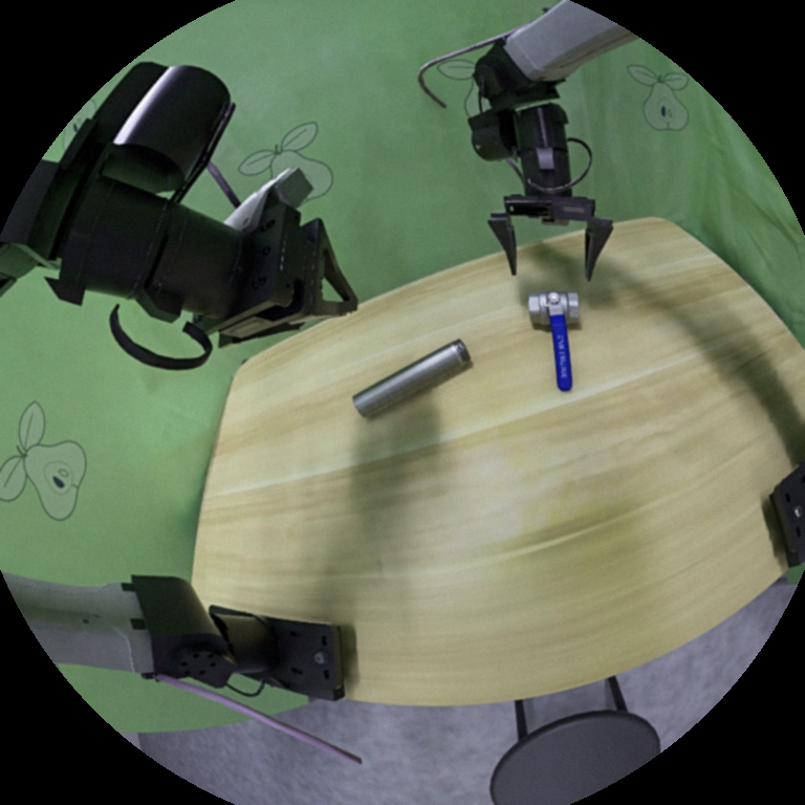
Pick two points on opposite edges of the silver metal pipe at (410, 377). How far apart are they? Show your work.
True span: about 14.8 cm
Opposite edges: (356, 407), (466, 348)
Apparent span = sqrt((466 - 356)^2 + (407 - 348)^2) = 125 px
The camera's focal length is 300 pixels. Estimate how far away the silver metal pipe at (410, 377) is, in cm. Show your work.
Depth = focal length * true span / apparent span = 300 * 14.8 / 125 = 35.5 cm
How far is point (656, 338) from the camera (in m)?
0.268
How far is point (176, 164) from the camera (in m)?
0.082
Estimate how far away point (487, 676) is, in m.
0.172
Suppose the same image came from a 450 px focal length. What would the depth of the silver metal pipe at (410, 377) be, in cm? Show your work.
Depth = focal length * true span / apparent span = 450 * 14.8 / 125 = 53.3 cm
